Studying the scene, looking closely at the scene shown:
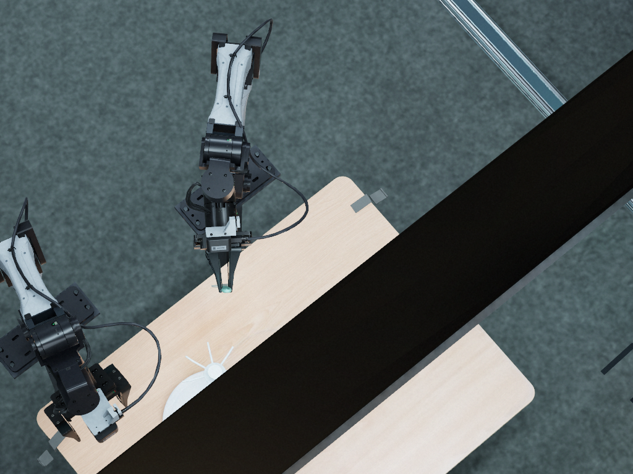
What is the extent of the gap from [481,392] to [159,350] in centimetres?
75.3

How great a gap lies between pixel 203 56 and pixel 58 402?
5.048 ft

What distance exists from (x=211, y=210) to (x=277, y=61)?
1.289 meters

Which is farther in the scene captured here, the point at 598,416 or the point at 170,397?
the point at 598,416

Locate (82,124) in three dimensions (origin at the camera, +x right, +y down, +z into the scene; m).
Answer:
(-0.558, -0.268, 4.399)

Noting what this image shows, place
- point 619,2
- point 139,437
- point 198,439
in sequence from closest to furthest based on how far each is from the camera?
point 198,439 < point 139,437 < point 619,2

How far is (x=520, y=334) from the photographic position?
168.85 inches

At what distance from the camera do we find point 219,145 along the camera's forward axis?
3.250 m

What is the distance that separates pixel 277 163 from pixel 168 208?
0.280 m

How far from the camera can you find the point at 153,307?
168.14 inches

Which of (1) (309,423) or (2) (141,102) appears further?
(2) (141,102)

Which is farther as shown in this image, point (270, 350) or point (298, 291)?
point (298, 291)

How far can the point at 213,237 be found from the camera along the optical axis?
3.174 m

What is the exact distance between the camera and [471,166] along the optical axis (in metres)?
4.408

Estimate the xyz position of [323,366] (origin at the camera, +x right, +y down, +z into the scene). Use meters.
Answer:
(0.006, 0.101, 1.442)

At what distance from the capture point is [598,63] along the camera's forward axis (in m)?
4.504

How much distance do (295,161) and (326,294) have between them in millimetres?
2943

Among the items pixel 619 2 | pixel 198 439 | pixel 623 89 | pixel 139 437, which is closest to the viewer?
pixel 198 439

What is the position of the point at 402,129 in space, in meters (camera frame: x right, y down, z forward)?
(0.206, -0.259, 4.430)

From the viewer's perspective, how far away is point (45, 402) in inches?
165.09

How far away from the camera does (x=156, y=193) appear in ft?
14.287

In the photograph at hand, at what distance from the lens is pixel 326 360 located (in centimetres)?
144.4

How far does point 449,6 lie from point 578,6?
0.326 m
